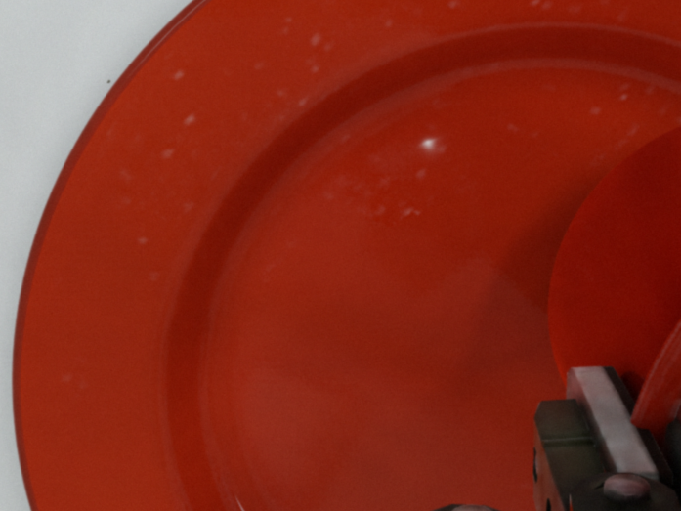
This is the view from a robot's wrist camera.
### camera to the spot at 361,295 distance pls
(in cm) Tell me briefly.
The spot at 361,295 is at a depth of 27.2 cm.

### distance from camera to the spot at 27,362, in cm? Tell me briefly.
The camera depth at the spot at 27,362 is 25.6 cm.

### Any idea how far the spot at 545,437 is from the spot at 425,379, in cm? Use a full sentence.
A string stretched from the spot at 545,437 to the spot at 425,379 would measure 12.9 cm.

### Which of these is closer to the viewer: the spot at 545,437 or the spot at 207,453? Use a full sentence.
Measured from the camera, the closer of the spot at 545,437 and the spot at 207,453 is the spot at 545,437.

